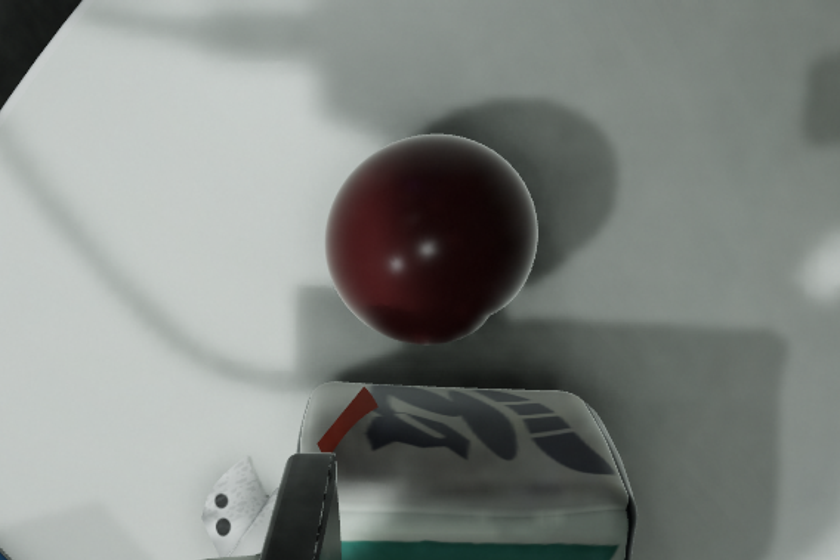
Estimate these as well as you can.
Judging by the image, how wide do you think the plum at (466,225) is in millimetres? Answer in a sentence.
That'd be about 54 millimeters.
